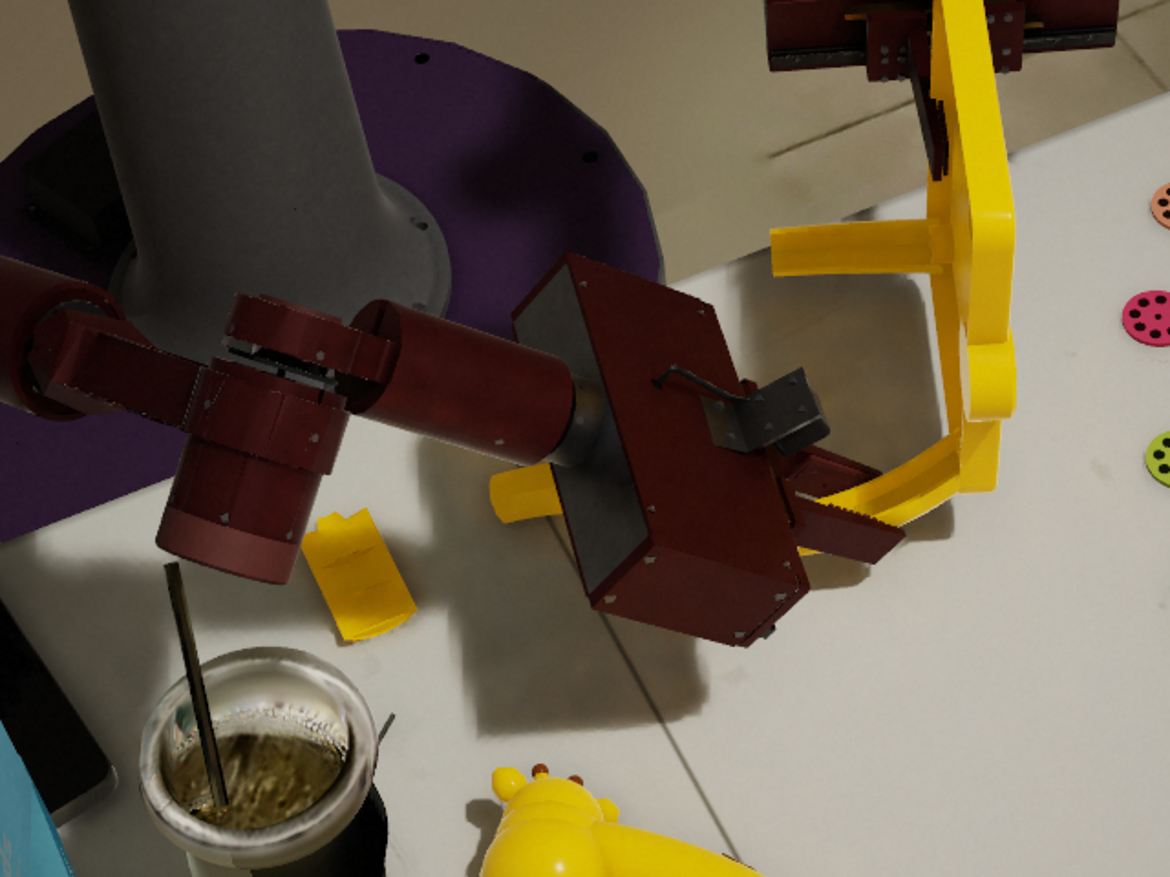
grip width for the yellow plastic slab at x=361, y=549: 4 centimetres
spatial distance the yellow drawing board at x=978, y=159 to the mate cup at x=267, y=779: 37 centimetres
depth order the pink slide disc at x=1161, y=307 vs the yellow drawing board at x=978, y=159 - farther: the pink slide disc
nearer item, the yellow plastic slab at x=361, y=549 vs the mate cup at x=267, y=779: the mate cup
